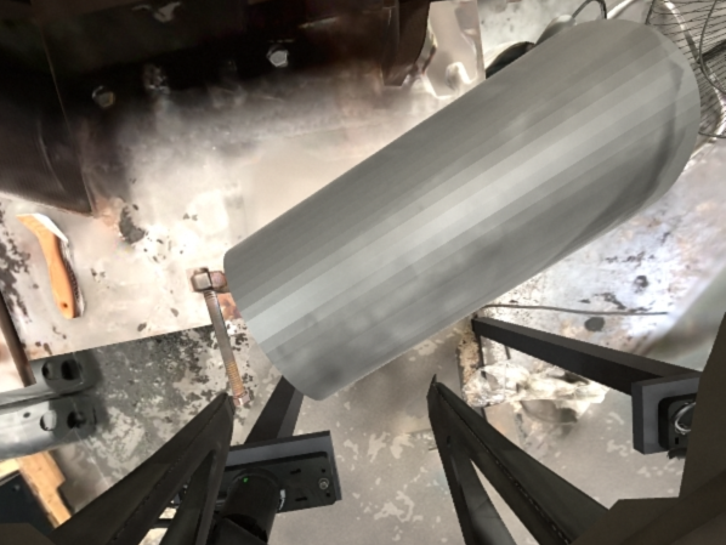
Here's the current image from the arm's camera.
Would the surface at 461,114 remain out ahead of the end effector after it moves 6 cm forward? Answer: yep
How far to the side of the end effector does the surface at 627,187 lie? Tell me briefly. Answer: Should be 19.5 cm right.
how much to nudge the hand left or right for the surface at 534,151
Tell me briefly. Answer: 12.5 cm right to line up with the surface at 534,151.
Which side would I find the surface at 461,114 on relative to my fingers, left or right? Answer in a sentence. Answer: The answer is right.
